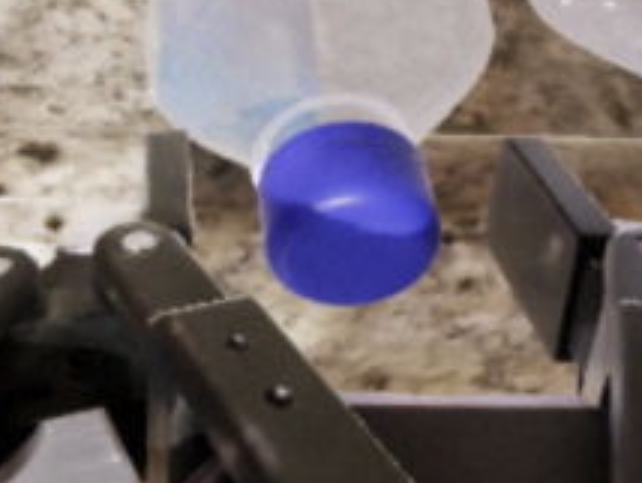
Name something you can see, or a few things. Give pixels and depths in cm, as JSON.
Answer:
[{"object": "water bottle", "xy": [325, 13], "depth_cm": 17.5}]

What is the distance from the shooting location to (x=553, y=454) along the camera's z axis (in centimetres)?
9.9

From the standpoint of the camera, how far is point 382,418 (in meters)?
0.100

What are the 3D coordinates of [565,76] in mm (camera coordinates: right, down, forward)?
(78, -54, 318)

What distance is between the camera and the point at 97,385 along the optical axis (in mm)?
122

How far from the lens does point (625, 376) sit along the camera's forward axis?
10.1 centimetres

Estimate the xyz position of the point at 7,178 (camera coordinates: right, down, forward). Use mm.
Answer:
(-82, -16, 242)

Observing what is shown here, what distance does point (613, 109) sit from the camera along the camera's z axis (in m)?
0.309

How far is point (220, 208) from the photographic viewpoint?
25.1 centimetres

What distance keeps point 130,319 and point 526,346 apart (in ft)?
0.699

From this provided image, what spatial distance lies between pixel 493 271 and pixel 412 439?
0.182 meters

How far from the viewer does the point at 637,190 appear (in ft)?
0.884

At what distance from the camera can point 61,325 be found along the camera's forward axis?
0.115 meters
